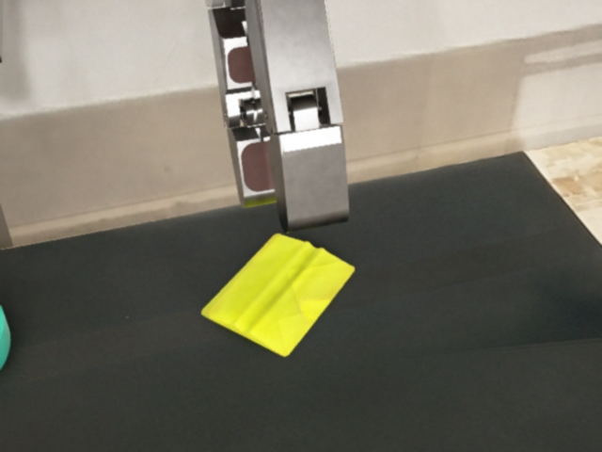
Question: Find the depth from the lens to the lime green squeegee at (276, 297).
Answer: 54.0 cm

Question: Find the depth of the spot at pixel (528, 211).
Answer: 61.8 cm

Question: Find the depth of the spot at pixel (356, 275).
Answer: 56.3 cm

